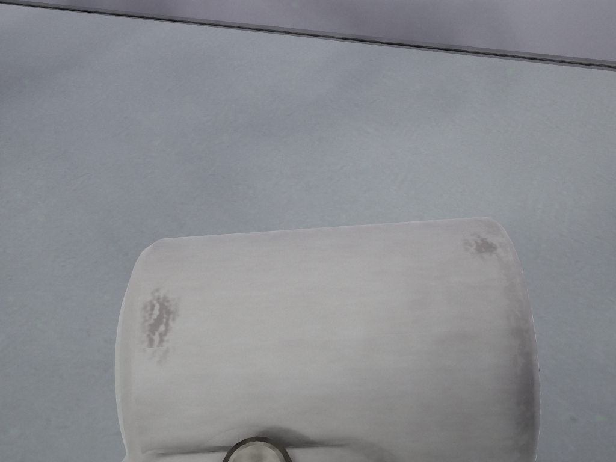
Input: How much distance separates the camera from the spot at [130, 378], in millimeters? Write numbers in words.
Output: seventy-four millimetres
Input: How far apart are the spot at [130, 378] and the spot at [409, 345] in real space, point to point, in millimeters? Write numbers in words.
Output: thirty millimetres
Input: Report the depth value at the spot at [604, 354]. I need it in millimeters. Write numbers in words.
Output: two hundred fifty-one millimetres
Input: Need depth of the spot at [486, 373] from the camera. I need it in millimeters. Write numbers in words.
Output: seventy-three millimetres
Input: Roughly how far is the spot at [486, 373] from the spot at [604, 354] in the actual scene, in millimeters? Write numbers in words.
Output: two hundred two millimetres
